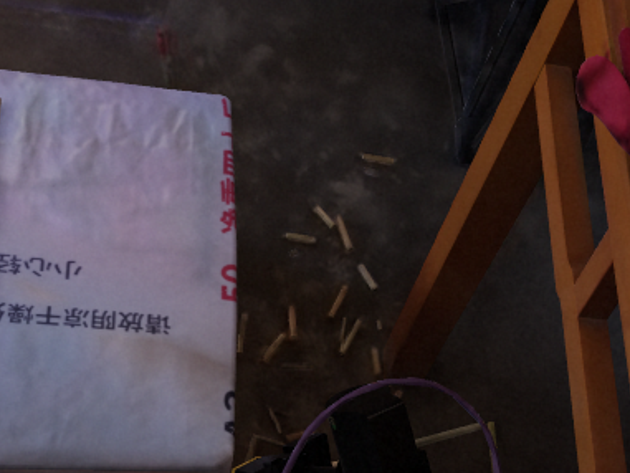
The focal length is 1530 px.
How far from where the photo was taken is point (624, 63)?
1156 mm

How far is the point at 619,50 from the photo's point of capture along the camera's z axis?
1196 mm

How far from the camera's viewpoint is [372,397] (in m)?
1.26

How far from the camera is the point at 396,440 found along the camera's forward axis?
1.24m

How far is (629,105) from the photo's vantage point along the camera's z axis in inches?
44.20

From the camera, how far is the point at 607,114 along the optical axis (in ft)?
3.74
